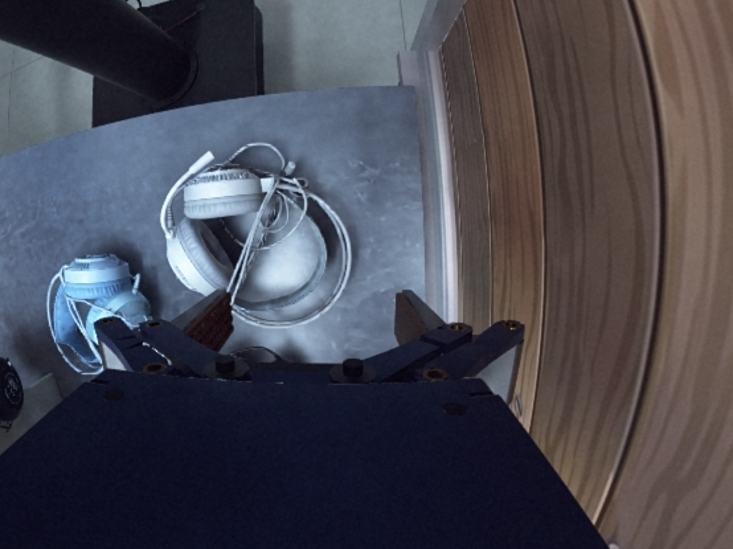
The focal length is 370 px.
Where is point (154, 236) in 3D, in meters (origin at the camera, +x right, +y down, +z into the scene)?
(-0.305, -0.053, 0.476)

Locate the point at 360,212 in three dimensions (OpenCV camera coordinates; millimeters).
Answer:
(-7, -81, 483)

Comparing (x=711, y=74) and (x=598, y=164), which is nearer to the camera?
(x=711, y=74)

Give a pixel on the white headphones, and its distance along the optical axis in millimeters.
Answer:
(204, 258), 388 millimeters

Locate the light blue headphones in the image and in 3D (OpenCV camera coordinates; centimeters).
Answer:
(136, 310), at (-30.8, 5.2, 43.7)

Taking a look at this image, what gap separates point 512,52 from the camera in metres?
0.254

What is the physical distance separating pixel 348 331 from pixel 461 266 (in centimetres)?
18.6

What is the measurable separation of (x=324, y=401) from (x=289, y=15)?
139.0cm

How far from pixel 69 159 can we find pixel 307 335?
0.475 m

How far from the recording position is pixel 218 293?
0.157 metres

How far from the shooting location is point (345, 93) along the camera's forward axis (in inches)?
17.65

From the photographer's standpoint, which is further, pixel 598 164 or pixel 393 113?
pixel 393 113

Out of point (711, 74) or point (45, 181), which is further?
point (45, 181)

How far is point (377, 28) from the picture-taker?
1.096m

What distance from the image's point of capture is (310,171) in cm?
46.9

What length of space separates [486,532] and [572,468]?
251 millimetres

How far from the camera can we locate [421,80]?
19.45 inches

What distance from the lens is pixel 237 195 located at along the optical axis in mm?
383

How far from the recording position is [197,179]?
0.385 meters
